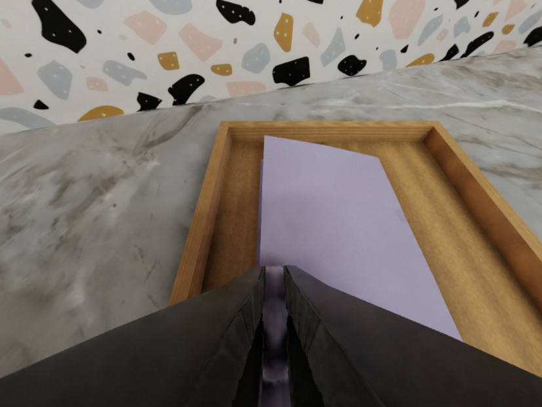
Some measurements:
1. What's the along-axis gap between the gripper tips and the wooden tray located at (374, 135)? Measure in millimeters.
Approximately 107 mm.
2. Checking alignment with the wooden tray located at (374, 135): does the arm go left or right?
Right.
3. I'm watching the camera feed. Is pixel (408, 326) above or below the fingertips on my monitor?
Below.
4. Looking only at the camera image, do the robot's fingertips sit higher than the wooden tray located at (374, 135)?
No.
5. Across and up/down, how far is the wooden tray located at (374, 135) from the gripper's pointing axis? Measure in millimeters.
Right 89 mm, up 70 mm.
